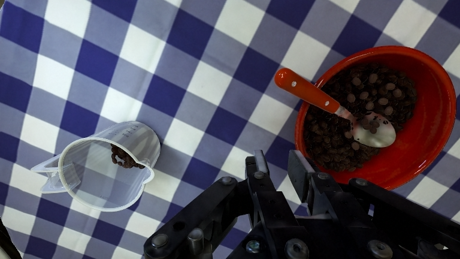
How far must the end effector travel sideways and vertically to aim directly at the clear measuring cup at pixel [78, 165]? left 0.199 m, then down 0.036 m
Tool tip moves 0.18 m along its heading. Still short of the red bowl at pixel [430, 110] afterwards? no
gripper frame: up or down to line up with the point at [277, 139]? down
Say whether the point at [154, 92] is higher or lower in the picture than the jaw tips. higher
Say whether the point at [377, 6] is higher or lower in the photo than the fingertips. higher
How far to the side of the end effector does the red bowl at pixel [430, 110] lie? right 0.182 m
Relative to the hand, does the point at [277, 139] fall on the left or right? right
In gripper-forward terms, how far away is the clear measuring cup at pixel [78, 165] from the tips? roughly 0.058 m
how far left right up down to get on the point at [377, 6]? right 0.125 m, then up 0.127 m
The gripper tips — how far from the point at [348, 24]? roughly 0.189 m
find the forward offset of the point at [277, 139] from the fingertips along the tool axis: roughly 0.122 m
